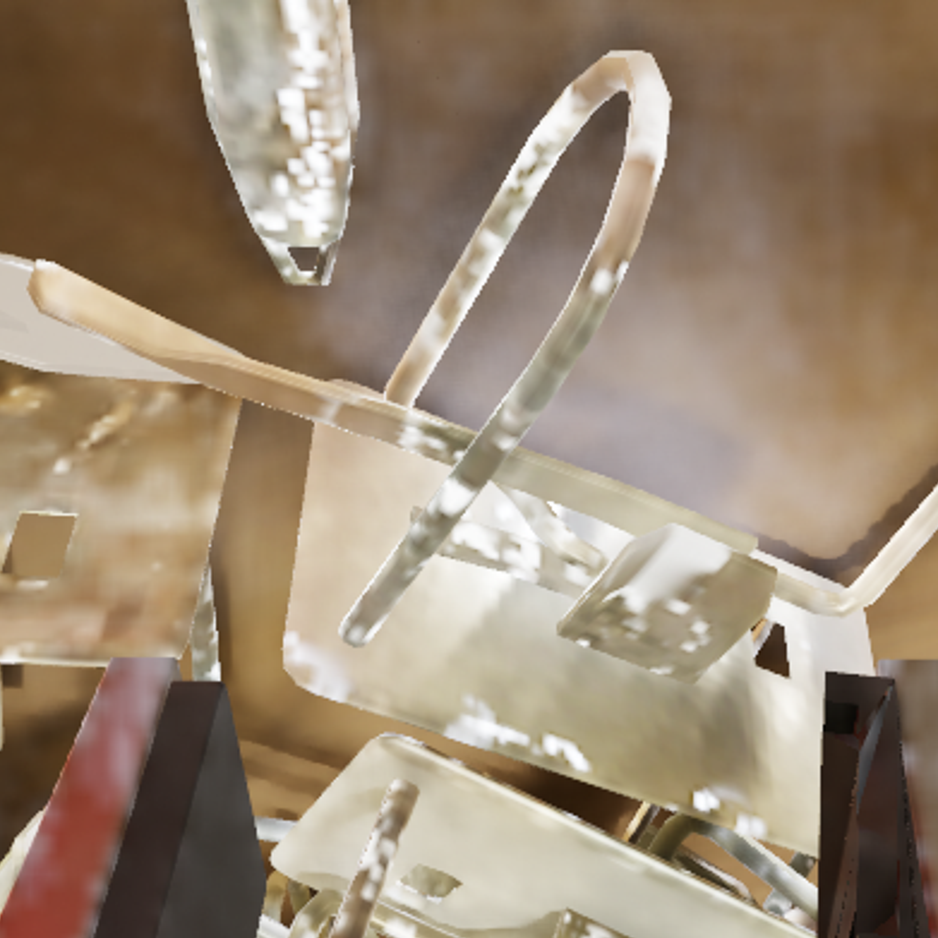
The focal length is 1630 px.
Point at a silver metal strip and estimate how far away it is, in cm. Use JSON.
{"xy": [308, 99], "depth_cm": 19.1}
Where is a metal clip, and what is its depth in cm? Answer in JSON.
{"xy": [430, 617], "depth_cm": 21.0}
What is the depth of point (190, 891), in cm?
8.8
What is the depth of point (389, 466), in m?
0.223
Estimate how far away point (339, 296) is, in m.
0.219
